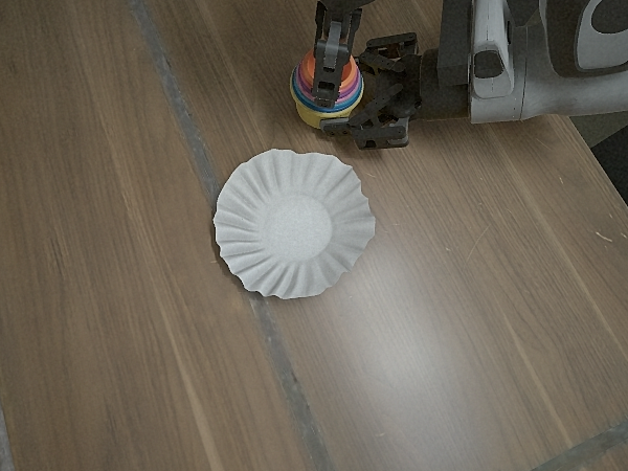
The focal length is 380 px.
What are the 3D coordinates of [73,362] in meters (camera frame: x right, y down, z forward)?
(-0.249, 0.132, 0.385)

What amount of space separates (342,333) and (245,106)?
304 millimetres

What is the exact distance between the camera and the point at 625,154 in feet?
2.25

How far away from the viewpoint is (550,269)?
1.460ft

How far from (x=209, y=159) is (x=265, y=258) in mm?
143

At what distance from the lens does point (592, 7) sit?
0.27 meters

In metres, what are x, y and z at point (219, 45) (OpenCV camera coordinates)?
(-0.127, -0.253, 0.499)

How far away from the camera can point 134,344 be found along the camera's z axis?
0.39 metres

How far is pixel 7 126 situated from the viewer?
449 mm

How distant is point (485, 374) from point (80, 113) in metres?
0.56

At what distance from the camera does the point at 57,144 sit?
44.7 centimetres

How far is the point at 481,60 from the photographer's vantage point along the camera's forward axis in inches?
13.00

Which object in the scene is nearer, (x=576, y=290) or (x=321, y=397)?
(x=321, y=397)

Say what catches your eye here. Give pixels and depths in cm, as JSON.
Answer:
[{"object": "white coffee filter", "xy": [281, 205], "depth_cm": 44.2}]

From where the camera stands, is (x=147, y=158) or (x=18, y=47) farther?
(x=18, y=47)

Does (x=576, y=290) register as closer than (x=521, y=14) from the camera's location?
Yes

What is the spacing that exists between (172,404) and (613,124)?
1.93 m

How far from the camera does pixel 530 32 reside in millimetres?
345
